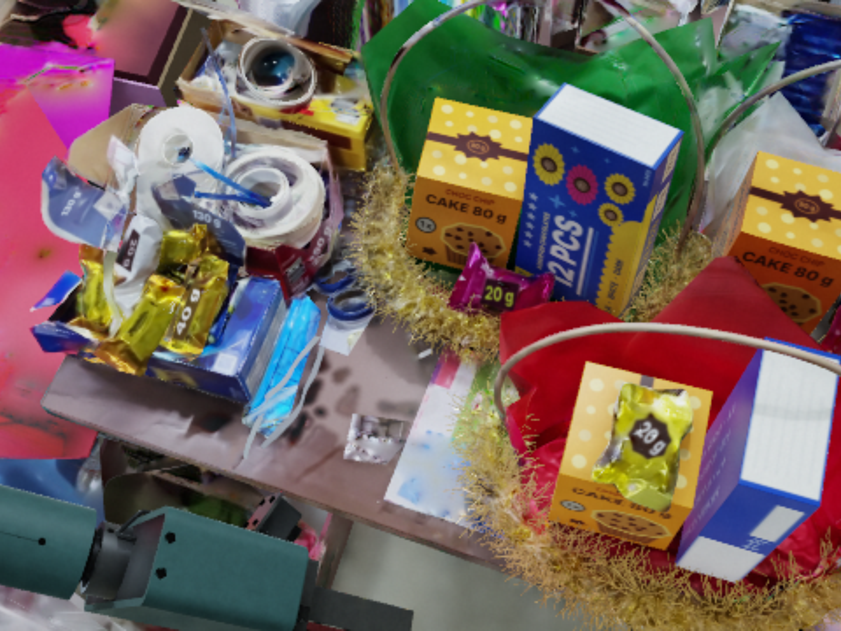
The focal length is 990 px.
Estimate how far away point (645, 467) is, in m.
0.614
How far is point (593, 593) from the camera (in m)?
0.704
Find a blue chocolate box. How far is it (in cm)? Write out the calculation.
Pixel: (608, 193)
Edges: (525, 181), (660, 220)
Size in pixels = sqrt((660 - 525)^2 + (220 - 181)^2) = 141 px
True size ≈ 10.4 cm
Depth = focal length * true size / size in pixels = 990 * 10.4 / 141 = 73.0 cm
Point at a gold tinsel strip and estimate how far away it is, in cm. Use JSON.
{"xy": [701, 616], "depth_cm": 66.7}
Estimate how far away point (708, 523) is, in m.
0.609
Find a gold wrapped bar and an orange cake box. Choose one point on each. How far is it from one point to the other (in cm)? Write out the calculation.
Gold wrapped bar: pixel (139, 347), depth ≈ 82.8 cm
Orange cake box: pixel (456, 149), depth ≈ 79.0 cm
Offset across the image ≈ 30.5 cm
Depth offset = 82.8 - 79.0 = 3.8 cm
Straight-line distance = sqrt(offset across the image^2 + depth offset^2) = sqrt(30.5^2 + 3.8^2) = 30.7 cm
